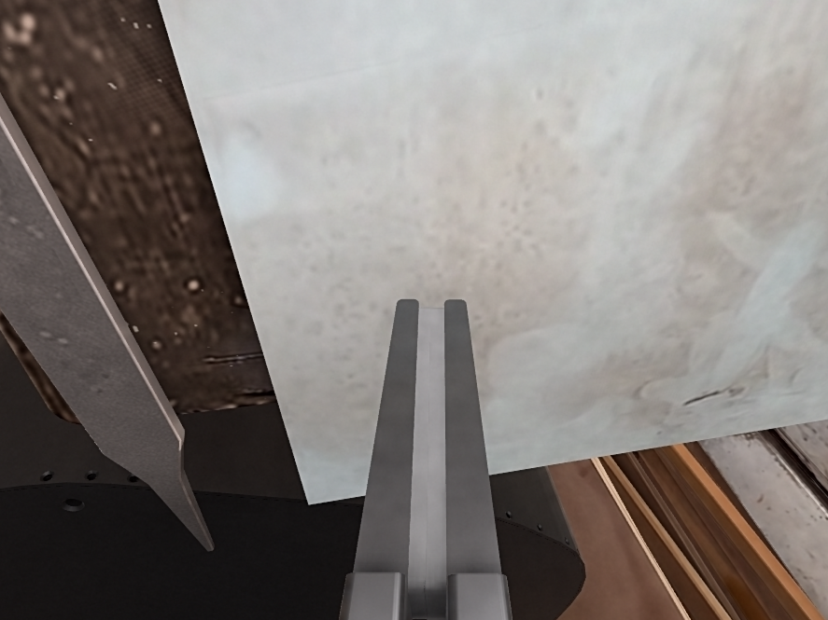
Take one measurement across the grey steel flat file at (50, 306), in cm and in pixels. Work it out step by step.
Real span ≈ 3.0 cm
Edge pixels: (13, 327), (102, 278)
Span in the image = √((102 - 13)² + (327 - 278)²) = 102 px
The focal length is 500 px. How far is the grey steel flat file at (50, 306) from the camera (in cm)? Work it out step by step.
Depth = focal length · real span / span in the image = 500 · 3.0 / 102 = 14.7 cm
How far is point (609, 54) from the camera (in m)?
0.121
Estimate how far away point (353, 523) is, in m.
0.357
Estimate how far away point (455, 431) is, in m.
0.079
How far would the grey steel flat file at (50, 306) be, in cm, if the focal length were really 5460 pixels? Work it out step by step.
Depth = focal length · real span / span in the image = 5460 · 3.0 / 102 = 160.6 cm
